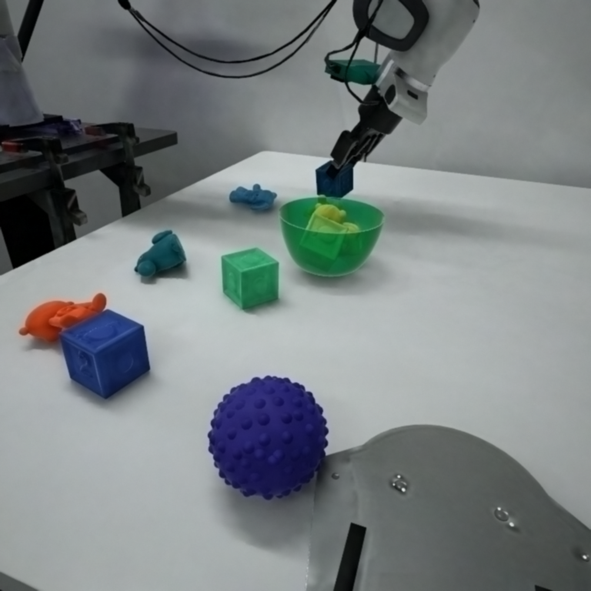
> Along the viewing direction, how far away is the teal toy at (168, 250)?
61.5 cm.
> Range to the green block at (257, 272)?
54.7 cm.
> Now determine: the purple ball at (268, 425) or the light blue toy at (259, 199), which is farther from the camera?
The light blue toy.
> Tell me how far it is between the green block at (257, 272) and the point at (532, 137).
92.7 cm.
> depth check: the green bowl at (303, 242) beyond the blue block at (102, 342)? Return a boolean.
True
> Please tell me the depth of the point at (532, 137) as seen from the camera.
111.4 cm.
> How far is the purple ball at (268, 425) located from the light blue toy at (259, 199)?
64.8 cm.
